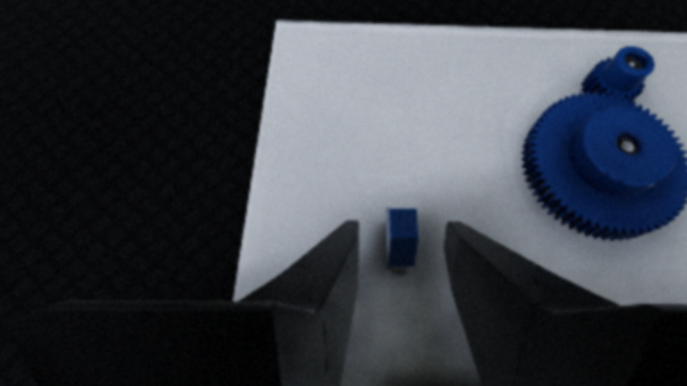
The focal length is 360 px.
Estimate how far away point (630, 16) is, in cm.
19.0
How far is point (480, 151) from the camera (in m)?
0.153
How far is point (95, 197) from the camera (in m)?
0.150
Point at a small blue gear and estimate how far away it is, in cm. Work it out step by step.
Location: (605, 72)
Opposite edges: (602, 59), (638, 95)
Span in the image = √((638 − 602)² + (95 − 59)²) = 51 px
Real span ≈ 2.2 cm
Distance from the camera = focal length × real span ÷ span in the image = 360 × 2.2 ÷ 51 = 15.5 cm
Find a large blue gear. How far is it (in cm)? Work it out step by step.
Location: (566, 145)
Opposite edges: (565, 224), (649, 112)
Span in the image = √((649 − 565)² + (224 − 112)²) = 140 px
Real span ≈ 5.3 cm
Distance from the camera = focal length × real span ÷ span in the image = 360 × 5.3 ÷ 140 = 13.6 cm
